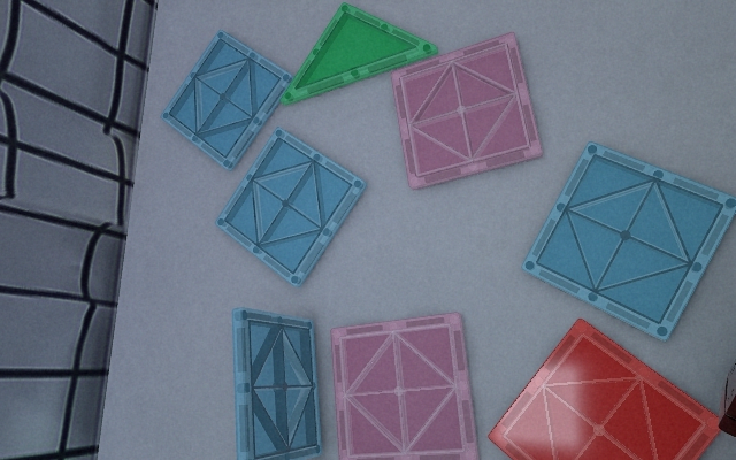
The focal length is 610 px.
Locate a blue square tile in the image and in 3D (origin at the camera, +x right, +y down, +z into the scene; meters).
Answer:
(275, 419), at (-0.045, 0.092, 0.300)

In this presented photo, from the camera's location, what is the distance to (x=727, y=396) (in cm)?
22.7

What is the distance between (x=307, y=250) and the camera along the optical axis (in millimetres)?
362

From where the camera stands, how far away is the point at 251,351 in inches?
11.45

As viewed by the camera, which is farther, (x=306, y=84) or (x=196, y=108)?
(x=196, y=108)

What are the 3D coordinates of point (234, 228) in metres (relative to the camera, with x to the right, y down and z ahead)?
(-0.084, -0.001, 0.385)

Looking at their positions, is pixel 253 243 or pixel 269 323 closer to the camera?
pixel 269 323

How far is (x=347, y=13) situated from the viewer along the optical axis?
15.27 inches

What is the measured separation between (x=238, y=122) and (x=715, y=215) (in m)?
0.280

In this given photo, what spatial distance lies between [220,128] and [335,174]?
0.310ft

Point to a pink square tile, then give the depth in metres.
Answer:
(475, 123), 0.340 metres

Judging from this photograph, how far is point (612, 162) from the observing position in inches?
12.11

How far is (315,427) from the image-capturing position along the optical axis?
1.104ft

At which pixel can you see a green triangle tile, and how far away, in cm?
(357,52), 37.9 cm

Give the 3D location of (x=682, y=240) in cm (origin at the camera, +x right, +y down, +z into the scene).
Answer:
(14.8, 0.5, 28.8)

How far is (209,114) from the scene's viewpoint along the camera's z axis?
41.2 centimetres

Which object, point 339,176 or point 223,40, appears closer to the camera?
point 339,176

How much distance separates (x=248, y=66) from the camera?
40.9 cm

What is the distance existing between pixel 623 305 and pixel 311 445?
175 millimetres

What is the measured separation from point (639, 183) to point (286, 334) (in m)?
0.194
